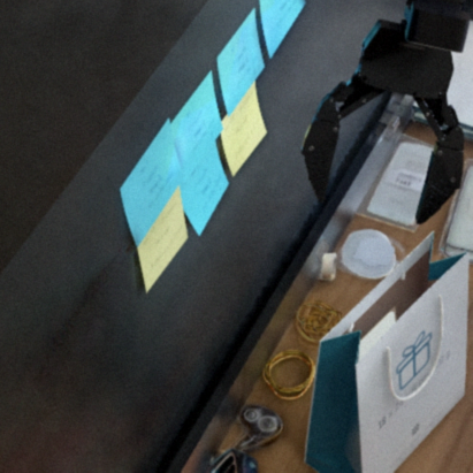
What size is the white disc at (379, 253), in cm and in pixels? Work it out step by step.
Physical size ≈ 4.2 cm
Endpoints: (360, 244), (391, 259)
Apparent size = √((391 − 360)² + (259 − 244)²) = 34 px
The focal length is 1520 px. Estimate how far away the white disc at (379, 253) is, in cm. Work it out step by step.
Distance from the camera = focal length × physical size / apparent size = 1520 × 4.2 / 34 = 187.8 cm
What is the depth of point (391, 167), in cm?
193.4
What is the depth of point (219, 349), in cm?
168.1
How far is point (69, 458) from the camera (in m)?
1.39
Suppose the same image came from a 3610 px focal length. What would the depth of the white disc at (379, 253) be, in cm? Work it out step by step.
Distance from the camera = focal length × physical size / apparent size = 3610 × 4.2 / 34 = 445.9 cm
